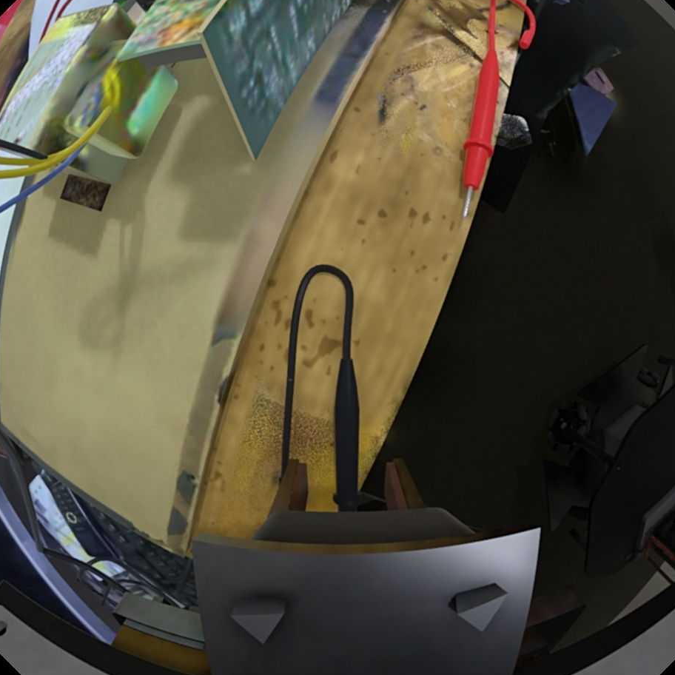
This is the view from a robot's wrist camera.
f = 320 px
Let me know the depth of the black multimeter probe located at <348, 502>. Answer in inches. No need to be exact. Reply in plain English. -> The black multimeter probe located at <348, 502> sits 5 in from the camera.
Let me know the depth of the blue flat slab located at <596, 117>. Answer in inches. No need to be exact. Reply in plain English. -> The blue flat slab located at <596, 117> sits 21 in from the camera.
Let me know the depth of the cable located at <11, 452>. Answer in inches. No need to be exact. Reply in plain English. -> The cable located at <11, 452> sits 6 in from the camera.
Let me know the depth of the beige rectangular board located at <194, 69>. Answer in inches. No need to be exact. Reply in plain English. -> The beige rectangular board located at <194, 69> sits 4 in from the camera.
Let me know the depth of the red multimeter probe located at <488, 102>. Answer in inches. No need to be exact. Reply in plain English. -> The red multimeter probe located at <488, 102> sits 4 in from the camera.
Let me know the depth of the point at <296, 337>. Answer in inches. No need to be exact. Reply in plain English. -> The point at <296, 337> sits 5 in from the camera.
